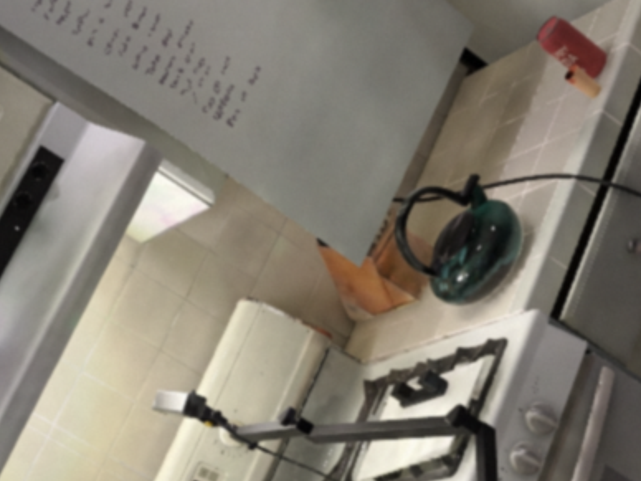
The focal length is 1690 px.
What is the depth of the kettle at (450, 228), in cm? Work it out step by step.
Physical size ≈ 22.0 cm
Endpoints: (413, 191), (503, 281)
Size in pixels = √((503 - 413)² + (281 - 191)²) = 127 px
Depth = focal length × physical size / size in pixels = 1690 × 22.0 / 127 = 292.8 cm
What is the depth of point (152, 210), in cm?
296.0
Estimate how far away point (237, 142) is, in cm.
286.0
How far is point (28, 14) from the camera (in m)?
2.69
